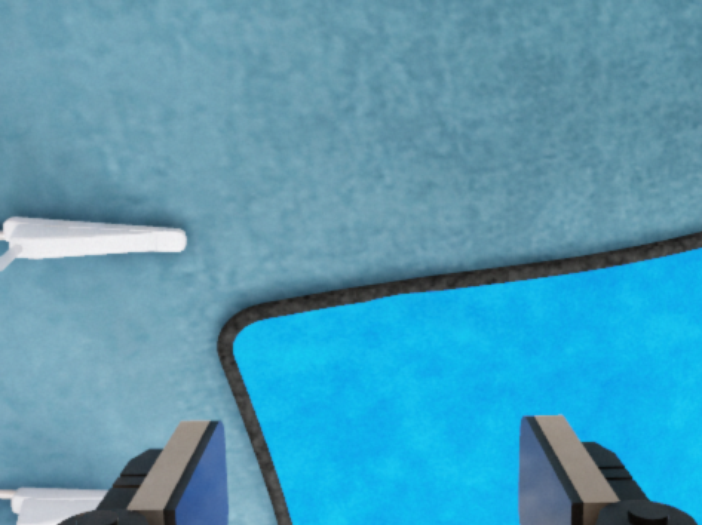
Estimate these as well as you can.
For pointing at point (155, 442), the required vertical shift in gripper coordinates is down.
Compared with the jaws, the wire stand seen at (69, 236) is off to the left.
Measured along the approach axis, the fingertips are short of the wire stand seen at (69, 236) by 246 mm.
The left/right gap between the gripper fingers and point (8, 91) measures 161 mm to the left.
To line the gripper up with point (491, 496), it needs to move 66 mm to the right.
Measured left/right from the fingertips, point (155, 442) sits 111 mm to the left.
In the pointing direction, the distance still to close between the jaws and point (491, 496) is 300 mm.
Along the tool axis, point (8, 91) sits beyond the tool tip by 263 mm.
